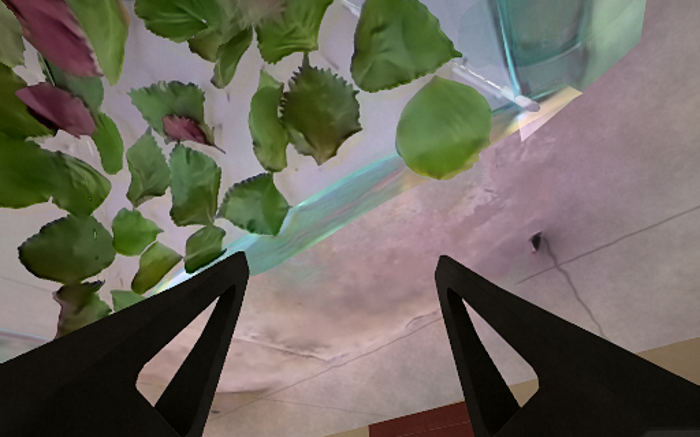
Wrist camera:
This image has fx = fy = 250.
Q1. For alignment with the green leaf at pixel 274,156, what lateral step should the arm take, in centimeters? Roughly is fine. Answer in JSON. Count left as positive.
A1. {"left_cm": 6}

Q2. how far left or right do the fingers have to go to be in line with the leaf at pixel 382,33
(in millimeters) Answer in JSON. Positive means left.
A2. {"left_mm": -27}

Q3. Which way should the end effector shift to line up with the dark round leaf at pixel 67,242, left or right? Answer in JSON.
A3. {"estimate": "left"}

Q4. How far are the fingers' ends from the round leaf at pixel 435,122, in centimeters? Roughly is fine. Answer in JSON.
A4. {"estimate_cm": 12}

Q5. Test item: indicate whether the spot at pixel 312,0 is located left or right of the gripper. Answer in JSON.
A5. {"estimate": "left"}

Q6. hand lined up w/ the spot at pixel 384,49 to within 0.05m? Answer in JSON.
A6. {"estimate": false}

